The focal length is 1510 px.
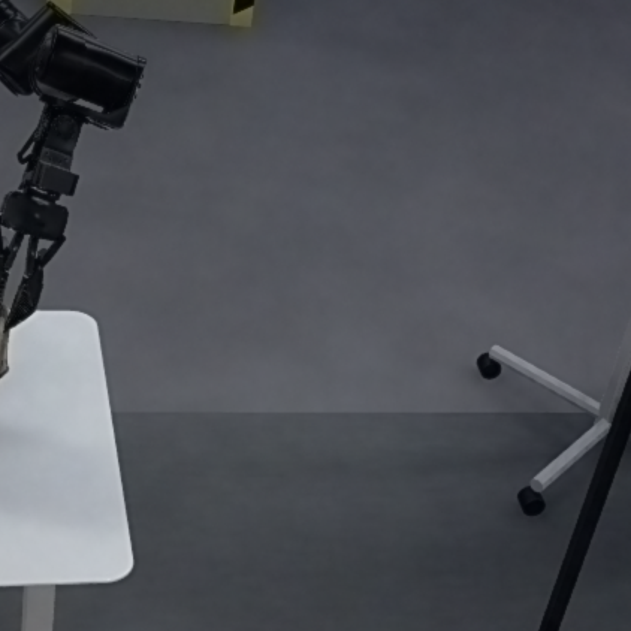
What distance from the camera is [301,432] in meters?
3.443

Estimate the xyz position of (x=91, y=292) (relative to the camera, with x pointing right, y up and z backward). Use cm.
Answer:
(-55.6, 5.7, -377.6)

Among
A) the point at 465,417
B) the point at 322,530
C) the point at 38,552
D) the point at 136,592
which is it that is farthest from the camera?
the point at 465,417

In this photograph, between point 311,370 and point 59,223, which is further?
point 311,370

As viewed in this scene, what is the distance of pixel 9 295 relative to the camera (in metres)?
3.709

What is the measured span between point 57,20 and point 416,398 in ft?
5.638

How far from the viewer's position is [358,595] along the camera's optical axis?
3033 mm

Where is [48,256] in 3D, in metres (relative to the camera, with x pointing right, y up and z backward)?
(-0.338, 0.074, -1.926)

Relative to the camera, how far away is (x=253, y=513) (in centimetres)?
318.9

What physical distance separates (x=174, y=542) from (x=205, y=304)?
2.895 feet

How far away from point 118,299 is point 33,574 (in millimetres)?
1967

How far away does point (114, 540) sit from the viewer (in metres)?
1.910

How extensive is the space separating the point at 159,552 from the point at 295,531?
29.9 centimetres

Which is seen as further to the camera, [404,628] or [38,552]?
[404,628]

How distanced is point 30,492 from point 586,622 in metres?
1.502

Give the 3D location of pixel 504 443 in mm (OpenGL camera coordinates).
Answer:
(444, -300, -3531)

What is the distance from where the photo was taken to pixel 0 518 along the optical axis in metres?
1.914

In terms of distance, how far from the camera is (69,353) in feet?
7.319

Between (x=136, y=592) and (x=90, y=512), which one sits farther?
(x=136, y=592)

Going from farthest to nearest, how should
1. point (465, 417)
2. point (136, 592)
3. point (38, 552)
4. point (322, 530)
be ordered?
point (465, 417), point (322, 530), point (136, 592), point (38, 552)

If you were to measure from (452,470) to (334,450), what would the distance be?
0.894 feet

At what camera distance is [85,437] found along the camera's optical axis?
2074mm

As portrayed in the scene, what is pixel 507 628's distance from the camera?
3.022m
